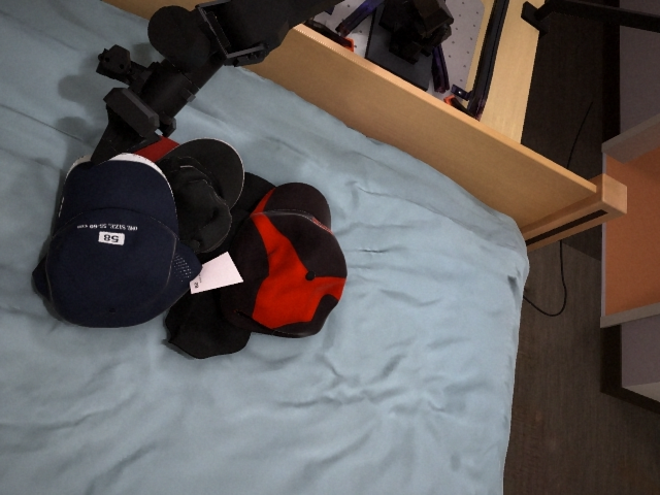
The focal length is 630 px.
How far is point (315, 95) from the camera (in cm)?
108.9
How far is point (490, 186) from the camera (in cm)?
123.0
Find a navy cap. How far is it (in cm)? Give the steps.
Location: (126, 239)
Edges: (97, 327), (154, 165)
Size in pixels = sqrt((154 - 97)^2 + (327 - 165)^2) = 172 px
Physical size ≈ 23.2 cm
Depth = focal length * physical size / size in pixels = 630 * 23.2 / 172 = 85.0 cm
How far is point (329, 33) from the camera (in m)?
1.131
